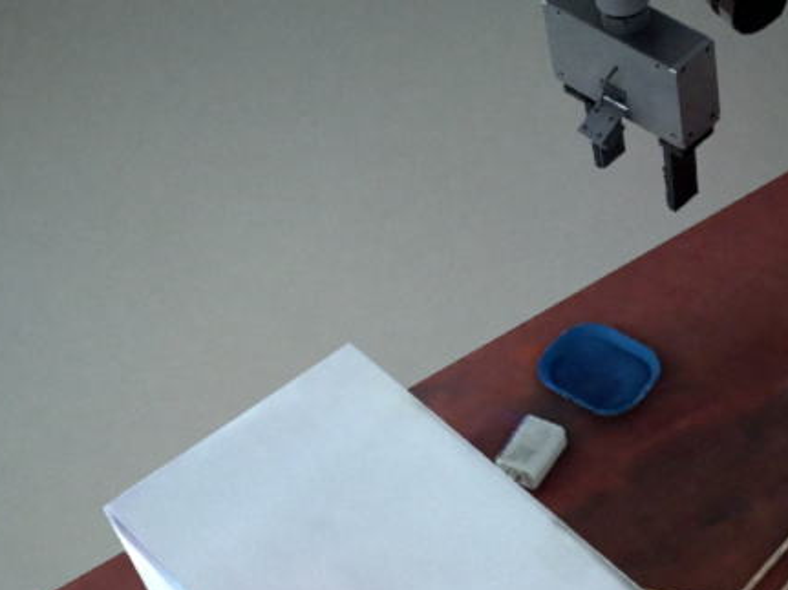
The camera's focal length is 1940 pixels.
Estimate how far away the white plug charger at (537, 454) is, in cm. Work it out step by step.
Physical size ≈ 4.0 cm
Edges: (512, 436), (551, 464)
Apparent size = √((551 − 512)² + (464 − 436)²) = 48 px
Depth = focal length × physical size / apparent size = 1940 × 4.0 / 48 = 161.7 cm
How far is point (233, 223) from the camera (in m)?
2.934
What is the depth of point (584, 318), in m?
1.724
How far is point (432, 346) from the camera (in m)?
2.722
